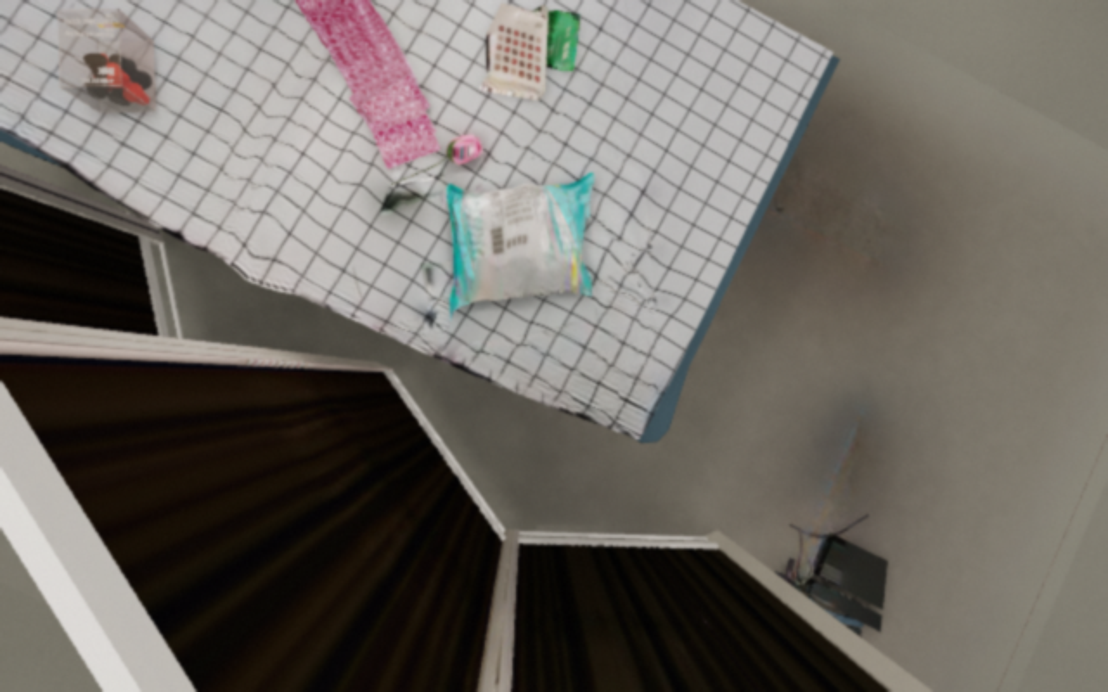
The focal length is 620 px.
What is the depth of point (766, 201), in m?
0.990
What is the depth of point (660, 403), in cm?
96.2
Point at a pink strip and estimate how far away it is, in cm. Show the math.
Position in the image: (364, 26)
Edges: (334, 61), (389, 30)
Apparent span = √((389 − 334)² + (61 − 30)²) = 63 px
Actual span ≈ 9.8 cm
Distance = focal length × actual span / apparent span = 620 × 9.8 / 63 = 96.4 cm
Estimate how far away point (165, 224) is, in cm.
92.7
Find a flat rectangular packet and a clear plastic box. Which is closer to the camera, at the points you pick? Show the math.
Flat rectangular packet: at (515, 59), depth ≈ 97.0 cm
Clear plastic box: at (103, 38), depth ≈ 85.3 cm
Comparison: 85.3 < 97.0
Closer to the camera: clear plastic box
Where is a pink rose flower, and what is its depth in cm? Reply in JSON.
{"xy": [463, 144], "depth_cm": 92.5}
